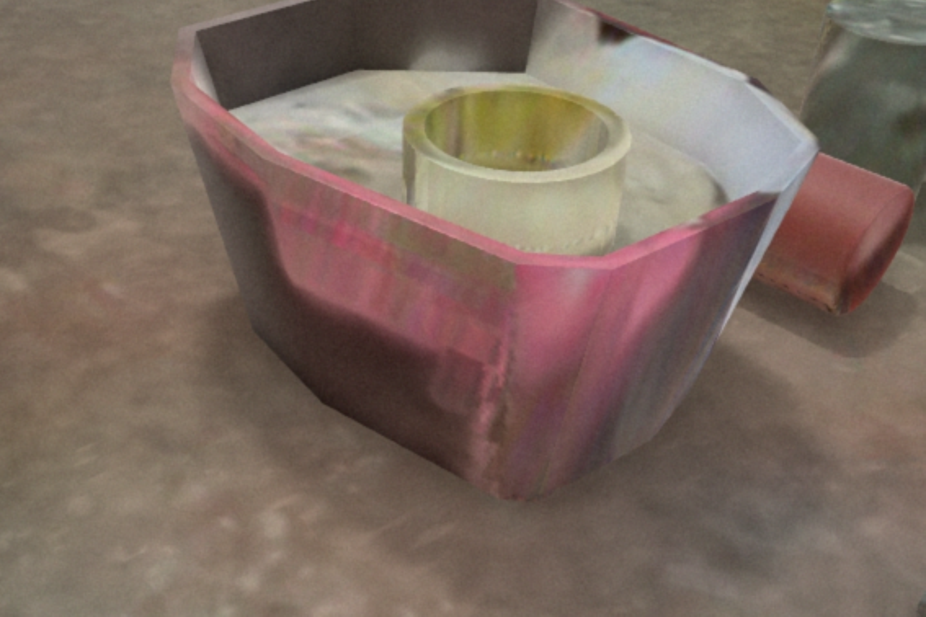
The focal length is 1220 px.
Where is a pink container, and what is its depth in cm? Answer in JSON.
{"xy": [624, 332], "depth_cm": 34.3}
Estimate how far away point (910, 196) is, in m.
0.470
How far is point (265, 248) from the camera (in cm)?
39.8
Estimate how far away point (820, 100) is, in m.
0.537
